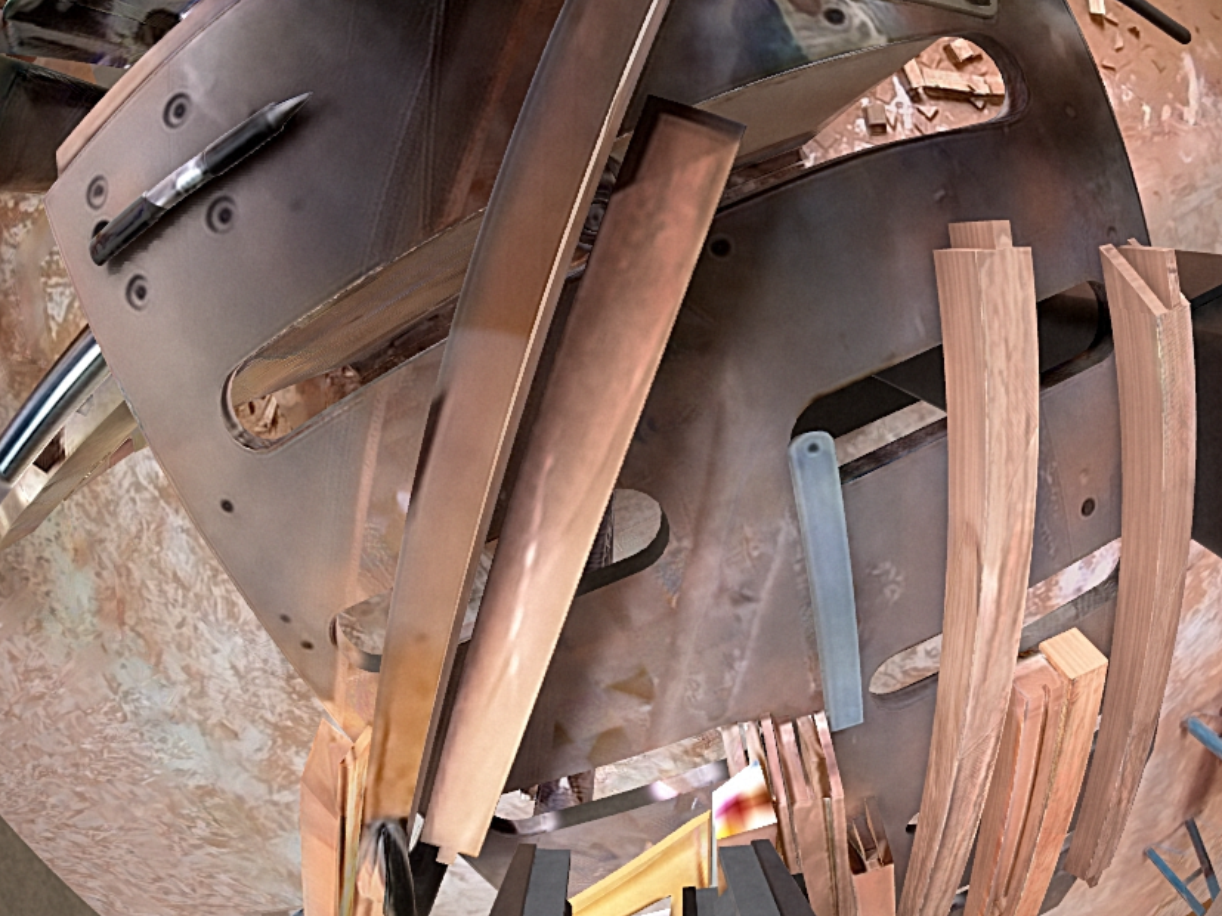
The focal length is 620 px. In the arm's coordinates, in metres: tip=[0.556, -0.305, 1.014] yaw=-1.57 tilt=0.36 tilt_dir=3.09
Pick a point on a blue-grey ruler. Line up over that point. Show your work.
Blue-grey ruler: at (838, 643)
Going straight down, the gripper lands at: (626, 342)
Offset right in the image: about 0.104 m
Offset up in the image: about -0.047 m
Image right, in the arm's axes = (cos(yaw), sin(yaw)) = (cos(-1.57), sin(-1.57)) = (0.001, -1.000)
Image up, in the arm's axes = (-sin(yaw), cos(yaw)) = (1.000, 0.001)
Move = offset right * image right + offset up * image up = 0.104 * (0.001, -1.000) + (-0.047) * (1.000, 0.001) = (-0.047, -0.104) m
Target = tip + move = (0.556, -0.305) + (-0.047, -0.104) = (0.509, -0.409) m
Length of the move = sqrt((-0.047)^2 + (-0.104)^2) = 0.114 m
Lined up to begin with (within 0.02 m)? 0.114 >= 0.02, so no
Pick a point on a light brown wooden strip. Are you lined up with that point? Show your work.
Light brown wooden strip: at (647, 223)
Going straight down, the gripper lands at: (626, 342)
Offset right in the image: about 0.002 m
Offset up in the image: about 0.141 m
Image right, in the arm's axes = (cos(yaw), sin(yaw)) = (cos(-1.57), sin(-1.57)) = (0.001, -1.000)
Image up, in the arm's axes = (-sin(yaw), cos(yaw)) = (1.000, 0.001)
Move = offset right * image right + offset up * image up = 0.002 * (0.001, -1.000) + 0.141 * (1.000, 0.001) = (0.141, -0.002) m
Target = tip + move = (0.556, -0.305) + (0.141, -0.002) = (0.697, -0.307) m
Length of the move = sqrt(0.141^2 + (-0.002)^2) = 0.141 m
Lined up (within 0.02 m)? 0.141 >= 0.02, so no
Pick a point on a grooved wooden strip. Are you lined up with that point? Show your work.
Grooved wooden strip: at (1033, 712)
Going straight down, the gripper lands at: (626, 342)
Offset right in the image: about 0.222 m
Offset up in the image: about -0.079 m
Image right, in the arm's axes = (cos(yaw), sin(yaw)) = (cos(-1.57), sin(-1.57)) = (0.001, -1.000)
Image up, in the arm's axes = (-sin(yaw), cos(yaw)) = (1.000, 0.001)
Move = offset right * image right + offset up * image up = 0.222 * (0.001, -1.000) + (-0.079) * (1.000, 0.001) = (-0.079, -0.222) m
Target = tip + move = (0.556, -0.305) + (-0.079, -0.222) = (0.477, -0.527) m
Length of the move = sqrt((-0.079)^2 + (-0.222)^2) = 0.236 m
Lined up (within 0.02 m)? 0.236 >= 0.02, so no
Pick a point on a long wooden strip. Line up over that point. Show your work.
Long wooden strip: at (1138, 668)
Going straight down, the gripper lands at: (626, 342)
Offset right in the image: about 0.308 m
Offset up in the image: about -0.063 m
Image right, in the arm's axes = (cos(yaw), sin(yaw)) = (cos(-1.57), sin(-1.57)) = (0.001, -1.000)
Image up, in the arm's axes = (-sin(yaw), cos(yaw)) = (1.000, 0.001)
Move = offset right * image right + offset up * image up = 0.308 * (0.001, -1.000) + (-0.063) * (1.000, 0.001) = (-0.063, -0.308) m
Target = tip + move = (0.556, -0.305) + (-0.063, -0.308) = (0.493, -0.613) m
Length of the move = sqrt((-0.063)^2 + (-0.308)^2) = 0.314 m
Lined up to begin with (within 0.02 m)? 0.314 >= 0.02, so no
